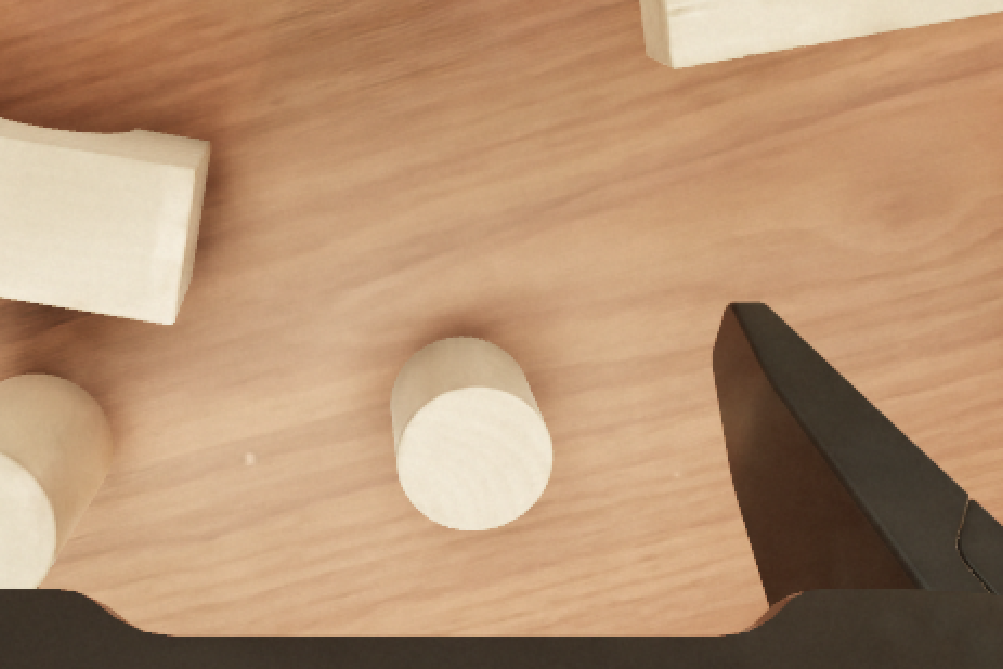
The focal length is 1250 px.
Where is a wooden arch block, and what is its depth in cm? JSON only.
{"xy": [44, 191], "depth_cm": 22.1}
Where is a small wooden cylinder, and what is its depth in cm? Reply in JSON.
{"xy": [449, 464], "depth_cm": 23.0}
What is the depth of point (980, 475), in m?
0.262
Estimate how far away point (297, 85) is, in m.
0.245
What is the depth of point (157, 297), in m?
0.225
